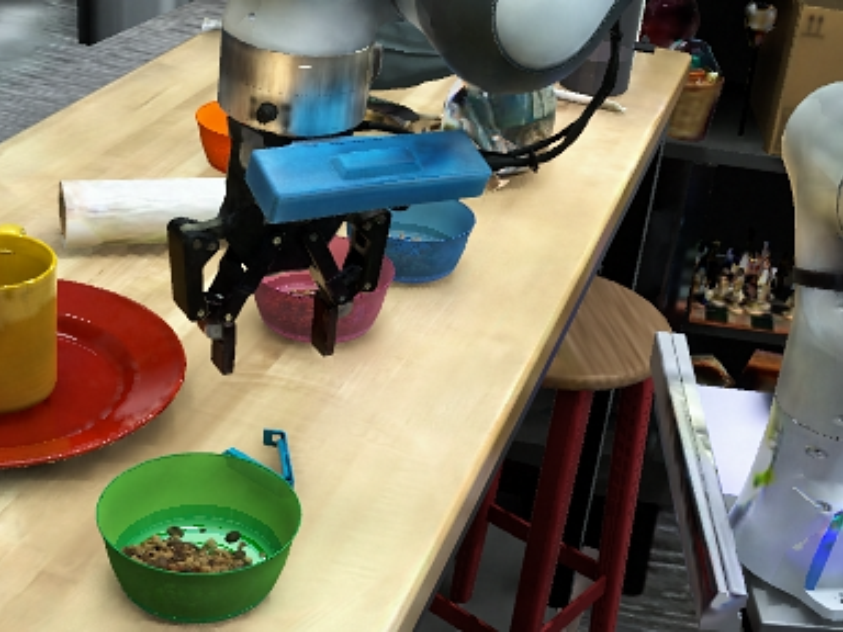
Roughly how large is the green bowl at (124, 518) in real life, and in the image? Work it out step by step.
Real size ≈ 11.3 cm
Opposite edges: (103, 537), (294, 537)
Apparent size = 294 − 103 = 191 px
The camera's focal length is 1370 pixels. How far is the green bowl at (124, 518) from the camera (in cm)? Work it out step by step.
Distance = focal length × real size ÷ apparent size = 1370 × 11.3 ÷ 191 = 81.1 cm
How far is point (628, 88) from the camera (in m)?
1.764
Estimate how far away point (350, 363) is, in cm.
107.0
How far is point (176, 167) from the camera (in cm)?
136.7
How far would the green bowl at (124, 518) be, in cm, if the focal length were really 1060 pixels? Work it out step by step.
Distance = focal length × real size ÷ apparent size = 1060 × 11.3 ÷ 191 = 62.7 cm
